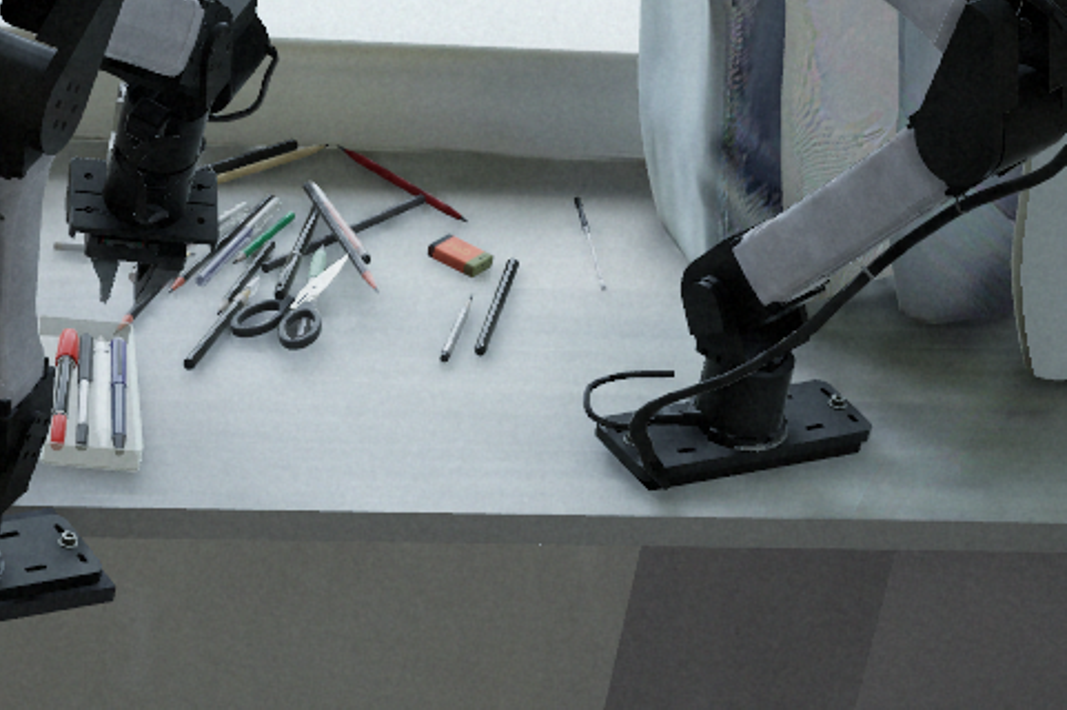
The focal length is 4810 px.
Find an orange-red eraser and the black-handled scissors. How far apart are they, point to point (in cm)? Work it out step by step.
Orange-red eraser: pixel (471, 256), depth ~ 356.2 cm
Black-handled scissors: pixel (289, 305), depth ~ 345.4 cm
Difference in the image plane ~ 13.8 cm
Depth difference = 356.2 - 345.4 = 10.8 cm
Distance = sqrt(difference in the image plane**2 + depth difference**2) = sqrt(13.8**2 + 10.8**2) = 17.5 cm
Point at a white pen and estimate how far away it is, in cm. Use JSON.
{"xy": [98, 349], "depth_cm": 336.3}
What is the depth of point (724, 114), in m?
3.500
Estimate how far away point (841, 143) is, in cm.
357.1
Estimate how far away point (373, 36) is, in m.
3.631
